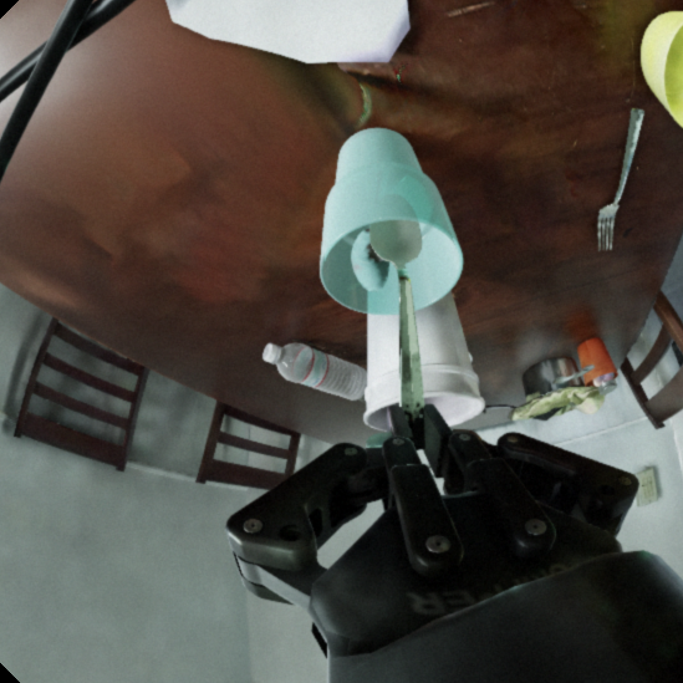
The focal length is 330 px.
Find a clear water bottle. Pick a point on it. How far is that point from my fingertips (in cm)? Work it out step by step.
Where the fingertips would meet: pixel (408, 421), depth ≈ 16.5 cm
Clear water bottle: pixel (319, 370), depth ≈ 52.0 cm
Forward = object depth - fingertip depth = 52.0 - 16.5 = 35.5 cm
Right of the fingertips ≈ -8.8 cm
Down from the fingertips ≈ 0.5 cm
Straight-line distance = √(forward² + right² + down²) = √(35.5² + (-8.8)² + 0.5²) = 36.6 cm
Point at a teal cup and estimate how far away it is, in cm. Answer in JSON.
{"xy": [367, 168], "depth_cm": 18.6}
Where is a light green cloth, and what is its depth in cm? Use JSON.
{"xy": [591, 403], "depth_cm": 59.1}
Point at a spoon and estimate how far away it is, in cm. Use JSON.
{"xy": [385, 235], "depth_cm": 20.8}
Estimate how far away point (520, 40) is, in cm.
15.5
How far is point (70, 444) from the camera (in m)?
0.732
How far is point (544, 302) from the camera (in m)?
0.456
